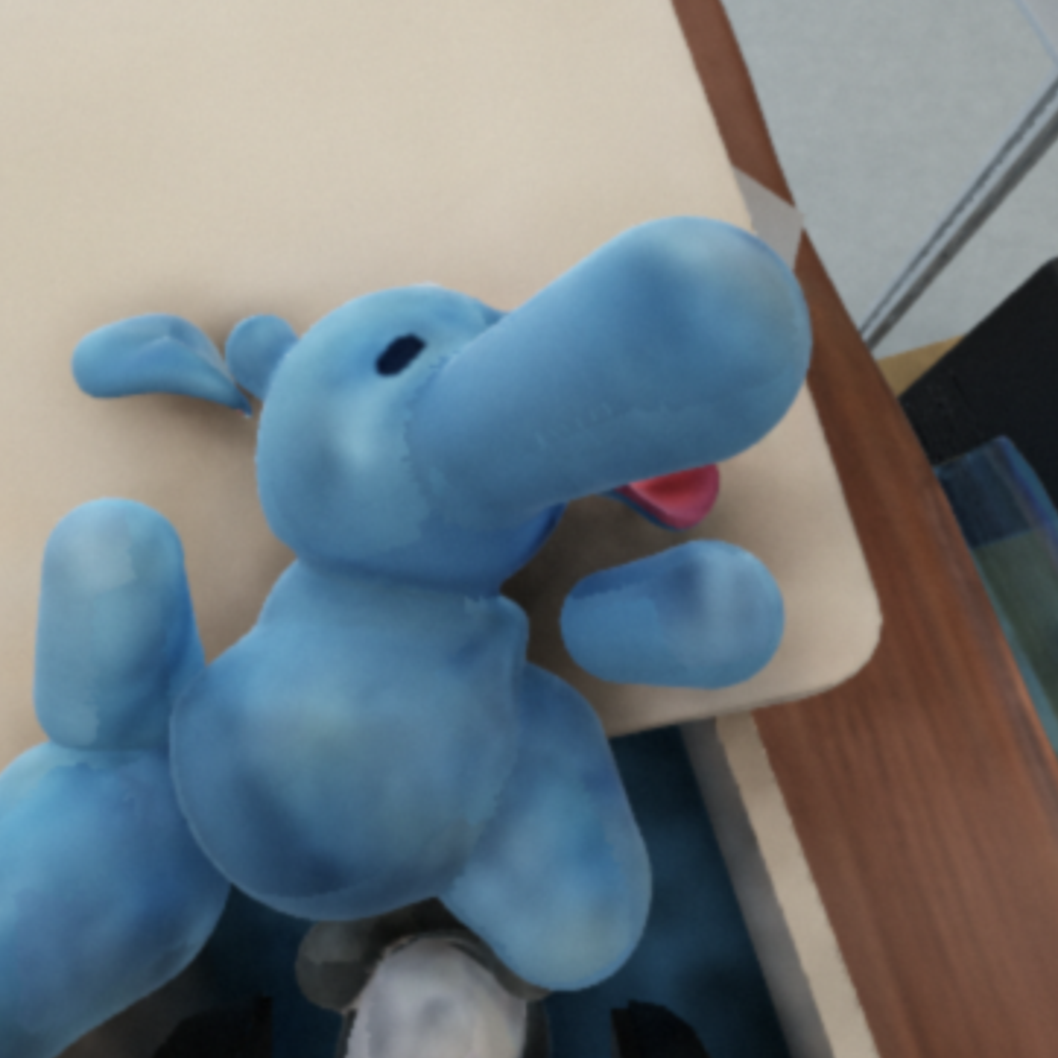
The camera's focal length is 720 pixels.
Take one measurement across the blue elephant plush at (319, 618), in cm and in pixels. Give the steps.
Physical span ≈ 6.0 cm
Edges: (265, 315), (372, 914)
Span in the image = sqrt((372 - 265)^2 + (914 - 315)^2) = 608 px
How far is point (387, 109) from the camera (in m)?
0.12
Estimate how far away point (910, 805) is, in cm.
17.4
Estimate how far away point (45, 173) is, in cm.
11.8
